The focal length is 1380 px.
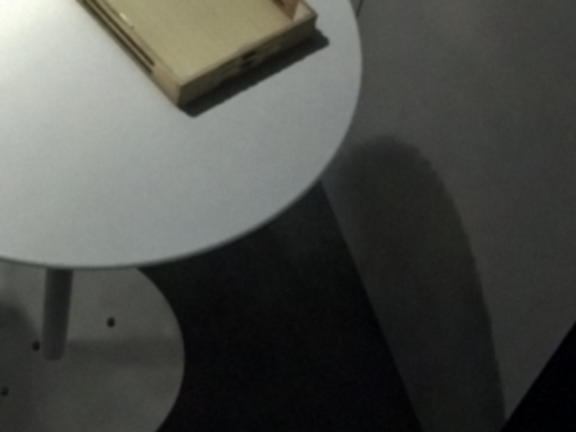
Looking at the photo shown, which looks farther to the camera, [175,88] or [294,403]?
[294,403]

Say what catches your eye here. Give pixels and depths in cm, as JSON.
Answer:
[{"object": "light wooden crate", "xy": [173, 0], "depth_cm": 224.0}]

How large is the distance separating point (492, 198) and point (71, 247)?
3.123ft

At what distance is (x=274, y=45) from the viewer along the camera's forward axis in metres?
2.188

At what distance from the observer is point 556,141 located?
91.98 inches

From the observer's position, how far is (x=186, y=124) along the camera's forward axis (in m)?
2.102

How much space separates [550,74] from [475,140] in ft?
1.066

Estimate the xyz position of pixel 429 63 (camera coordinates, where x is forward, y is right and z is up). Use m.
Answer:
(2.753, 0.283, 0.304)

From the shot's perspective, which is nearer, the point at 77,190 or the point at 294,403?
the point at 77,190

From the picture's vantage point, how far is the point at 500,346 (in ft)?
8.734

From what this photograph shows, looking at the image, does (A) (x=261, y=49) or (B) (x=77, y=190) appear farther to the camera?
(A) (x=261, y=49)

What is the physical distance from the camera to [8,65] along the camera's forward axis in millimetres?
2106

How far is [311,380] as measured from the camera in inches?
122.71

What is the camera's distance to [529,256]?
2.493 m

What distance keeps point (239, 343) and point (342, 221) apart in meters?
0.427

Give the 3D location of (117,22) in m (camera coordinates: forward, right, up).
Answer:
(2.133, -0.262, 0.297)

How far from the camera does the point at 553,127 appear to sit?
2338 mm

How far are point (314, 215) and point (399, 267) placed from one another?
382 mm
